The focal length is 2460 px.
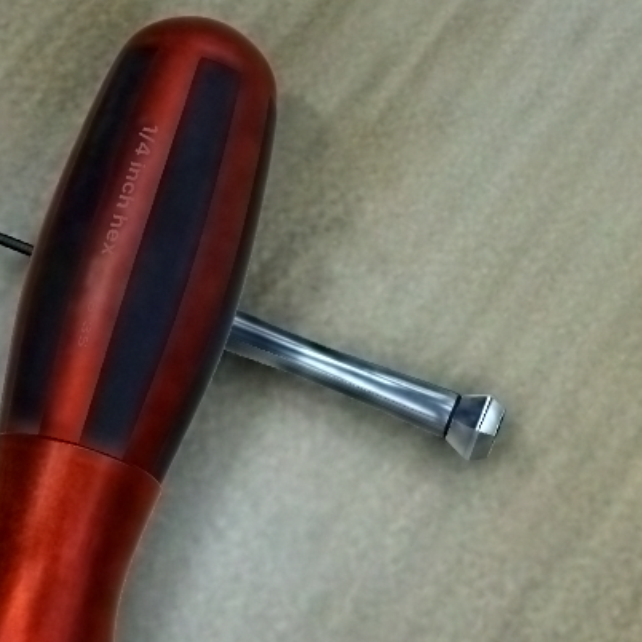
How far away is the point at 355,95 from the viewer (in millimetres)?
420

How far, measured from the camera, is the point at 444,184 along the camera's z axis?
0.41 m

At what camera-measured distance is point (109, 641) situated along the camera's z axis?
35.9 cm

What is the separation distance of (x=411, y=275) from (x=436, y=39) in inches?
1.78

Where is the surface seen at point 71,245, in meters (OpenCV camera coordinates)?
(-0.037, -0.011, 0.365)

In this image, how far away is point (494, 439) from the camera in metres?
0.39

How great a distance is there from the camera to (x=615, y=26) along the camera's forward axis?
42.9cm

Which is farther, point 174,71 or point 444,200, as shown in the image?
point 444,200

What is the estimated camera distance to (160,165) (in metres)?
0.37

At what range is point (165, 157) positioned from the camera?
368mm

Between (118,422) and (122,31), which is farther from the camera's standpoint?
(122,31)

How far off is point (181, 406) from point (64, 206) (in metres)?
0.04

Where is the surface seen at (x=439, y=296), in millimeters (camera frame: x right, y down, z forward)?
(20, -4, 406)

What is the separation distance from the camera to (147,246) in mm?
363

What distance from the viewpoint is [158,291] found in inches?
14.25

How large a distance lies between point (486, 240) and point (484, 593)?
0.06m

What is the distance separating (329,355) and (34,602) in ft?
0.23

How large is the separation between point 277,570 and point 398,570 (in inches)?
0.75

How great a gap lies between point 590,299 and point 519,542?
4.5 cm

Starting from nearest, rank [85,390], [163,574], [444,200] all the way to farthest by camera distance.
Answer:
[85,390]
[163,574]
[444,200]

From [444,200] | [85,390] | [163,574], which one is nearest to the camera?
[85,390]

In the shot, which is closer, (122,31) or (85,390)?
(85,390)

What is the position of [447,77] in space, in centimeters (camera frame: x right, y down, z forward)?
(2.2, -4.2, 42.3)
